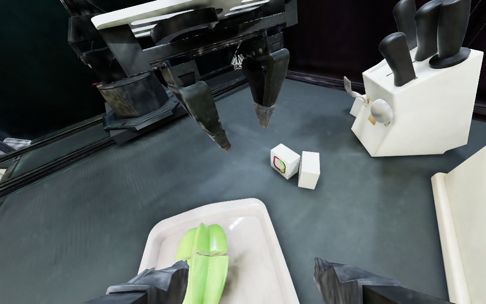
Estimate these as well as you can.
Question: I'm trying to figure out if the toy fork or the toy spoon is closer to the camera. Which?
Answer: toy spoon

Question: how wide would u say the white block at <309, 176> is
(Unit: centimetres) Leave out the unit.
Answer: 2.7

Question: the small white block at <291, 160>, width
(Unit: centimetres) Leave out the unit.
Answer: 5.1

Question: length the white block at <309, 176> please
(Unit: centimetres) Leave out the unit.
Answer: 5.1

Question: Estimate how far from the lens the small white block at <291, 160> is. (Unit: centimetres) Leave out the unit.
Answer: 20.1

